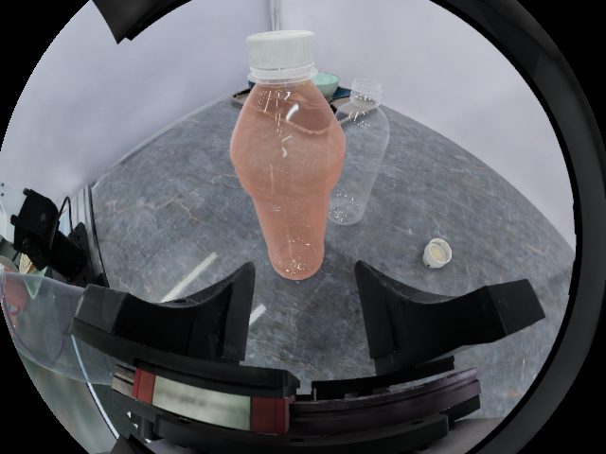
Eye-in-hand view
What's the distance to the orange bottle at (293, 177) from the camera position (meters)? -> Around 0.097m
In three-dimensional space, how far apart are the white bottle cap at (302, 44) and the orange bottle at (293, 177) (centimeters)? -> Around 5.9cm
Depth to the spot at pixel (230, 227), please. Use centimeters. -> Around 27.7cm
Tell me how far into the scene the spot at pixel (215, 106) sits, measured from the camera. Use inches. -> Around 19.4in
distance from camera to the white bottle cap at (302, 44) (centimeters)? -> Around 6.3cm
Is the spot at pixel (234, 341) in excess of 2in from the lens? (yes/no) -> Yes
